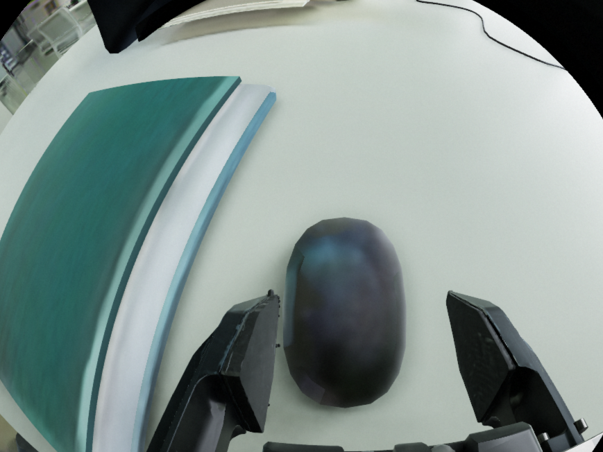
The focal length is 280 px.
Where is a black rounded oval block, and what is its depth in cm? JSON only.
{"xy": [345, 349], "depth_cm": 11.2}
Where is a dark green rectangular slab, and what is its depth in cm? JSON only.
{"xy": [83, 282], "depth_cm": 13.2}
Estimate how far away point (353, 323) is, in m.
0.115
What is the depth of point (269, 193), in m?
0.179
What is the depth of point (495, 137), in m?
0.206
